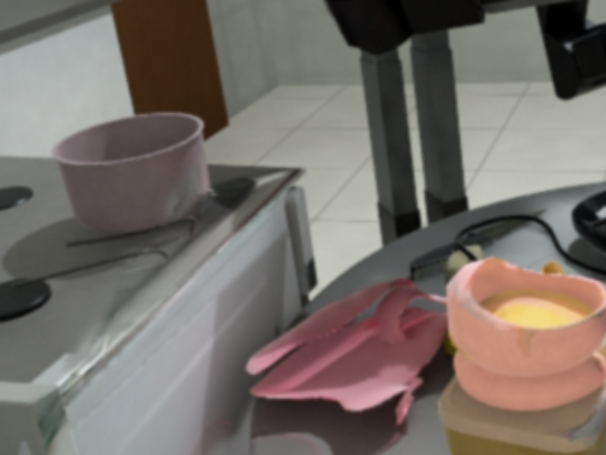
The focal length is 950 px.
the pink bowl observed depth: 692 mm
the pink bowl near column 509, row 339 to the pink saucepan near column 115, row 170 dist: 464 mm
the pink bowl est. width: 119 mm
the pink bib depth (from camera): 995 mm
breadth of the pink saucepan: 146 mm
